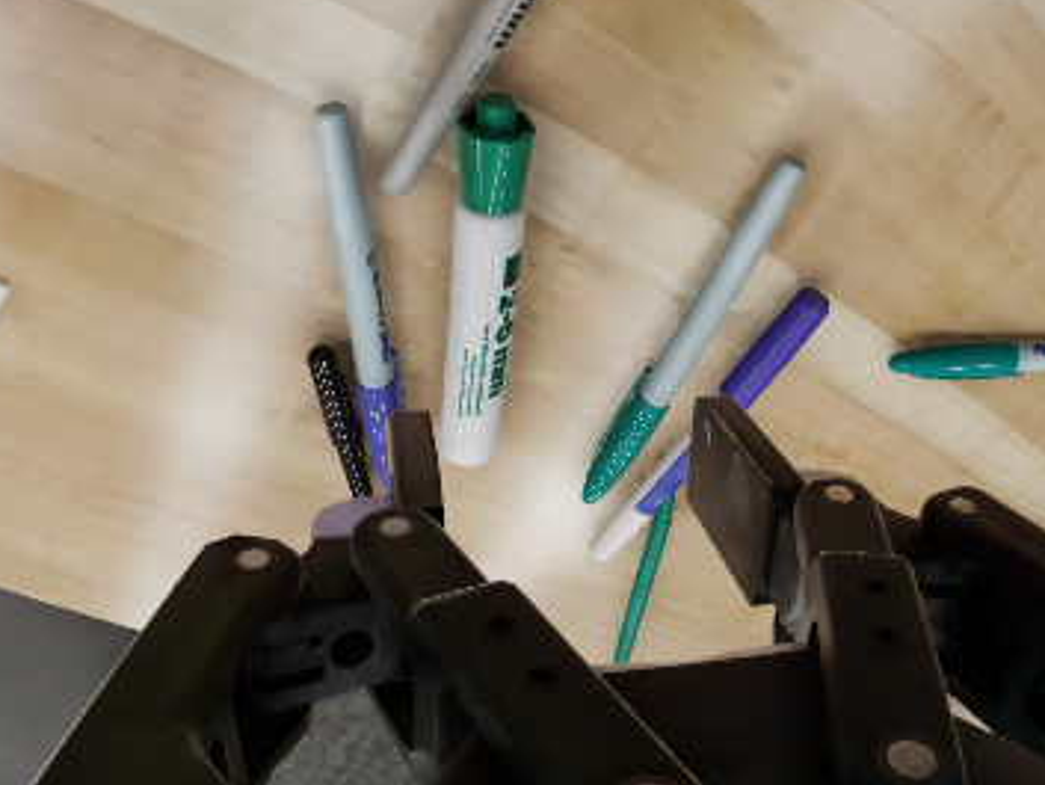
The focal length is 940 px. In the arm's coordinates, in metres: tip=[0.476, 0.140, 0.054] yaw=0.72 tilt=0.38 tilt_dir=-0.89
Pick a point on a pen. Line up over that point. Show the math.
Pen: pixel (333, 128)
Where the gripper would land: (507, 205)
Offset right in the image ≈ -0.041 m
Offset up in the image ≈ 0.017 m
Image right, in the arm's axes = (cos(yaw), sin(yaw)) = (cos(0.72), sin(0.72)) = (0.752, 0.659)
Image up, in the arm's axes = (-sin(yaw), cos(yaw)) = (-0.659, 0.752)
Move = offset right × image right + offset up × image up = -0.041 × (0.752, 0.659) + 0.017 × (-0.659, 0.752) = (-0.042, -0.014) m
Goal = tip + move = (0.476, 0.140) + (-0.042, -0.014) = (0.434, 0.126) m
Length of the move = √((-0.042)² + (-0.014)²) = 0.044 m
Lined up already (within 0.02 m)? 0.044 ≥ 0.02, so no
